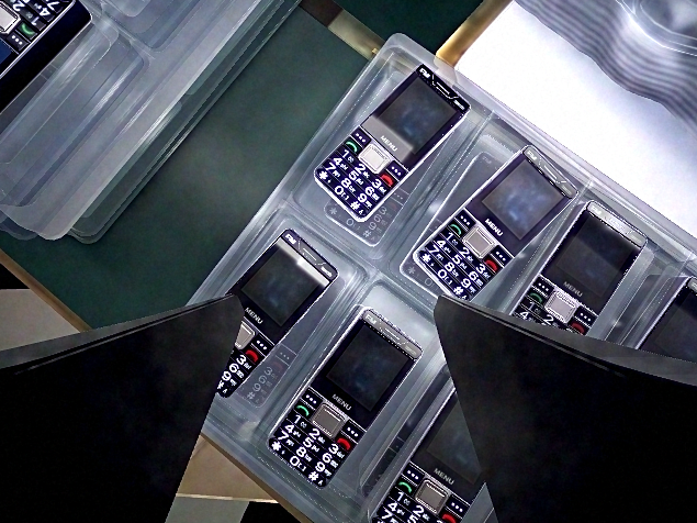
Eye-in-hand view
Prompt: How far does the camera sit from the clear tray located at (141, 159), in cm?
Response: 22.9 cm

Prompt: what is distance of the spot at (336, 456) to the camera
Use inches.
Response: 7.3 in

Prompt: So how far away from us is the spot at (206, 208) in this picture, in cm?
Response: 25.4 cm

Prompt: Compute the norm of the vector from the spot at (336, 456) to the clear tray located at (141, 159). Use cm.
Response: 27.4 cm

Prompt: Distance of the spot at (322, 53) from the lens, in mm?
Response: 263 mm

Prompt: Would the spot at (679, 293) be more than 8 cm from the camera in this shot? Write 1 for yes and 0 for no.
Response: 1

